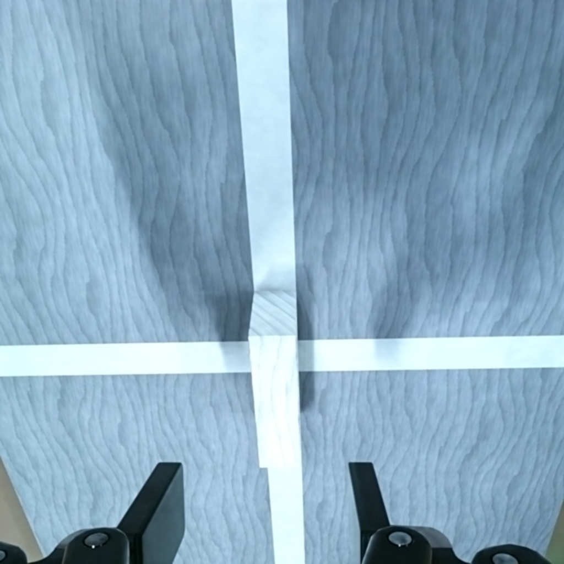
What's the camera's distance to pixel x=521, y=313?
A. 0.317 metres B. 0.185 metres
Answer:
B
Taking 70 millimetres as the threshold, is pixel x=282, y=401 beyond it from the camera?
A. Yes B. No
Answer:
A
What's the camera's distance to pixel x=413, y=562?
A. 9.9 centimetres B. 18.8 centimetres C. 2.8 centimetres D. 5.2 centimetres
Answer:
A
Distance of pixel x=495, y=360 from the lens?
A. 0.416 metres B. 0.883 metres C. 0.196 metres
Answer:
C
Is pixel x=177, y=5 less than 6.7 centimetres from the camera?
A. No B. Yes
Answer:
A
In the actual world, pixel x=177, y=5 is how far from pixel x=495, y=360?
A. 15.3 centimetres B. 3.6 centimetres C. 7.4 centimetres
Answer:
A
